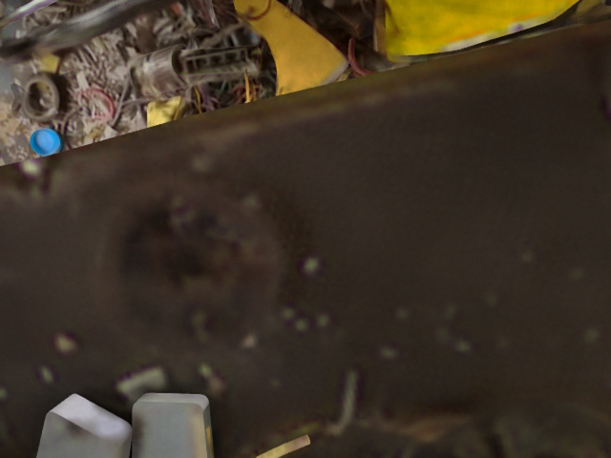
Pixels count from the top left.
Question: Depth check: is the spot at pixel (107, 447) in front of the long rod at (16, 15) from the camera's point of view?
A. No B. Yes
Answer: B. Yes

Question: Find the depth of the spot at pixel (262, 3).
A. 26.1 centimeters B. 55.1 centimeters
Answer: B. 55.1 centimeters

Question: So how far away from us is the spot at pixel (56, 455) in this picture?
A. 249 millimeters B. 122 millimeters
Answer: B. 122 millimeters

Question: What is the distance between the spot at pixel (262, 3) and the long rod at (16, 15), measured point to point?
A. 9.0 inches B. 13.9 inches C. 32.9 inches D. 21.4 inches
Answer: A. 9.0 inches

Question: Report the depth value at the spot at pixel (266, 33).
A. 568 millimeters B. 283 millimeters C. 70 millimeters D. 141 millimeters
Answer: A. 568 millimeters

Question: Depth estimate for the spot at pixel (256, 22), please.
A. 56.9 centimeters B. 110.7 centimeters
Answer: A. 56.9 centimeters

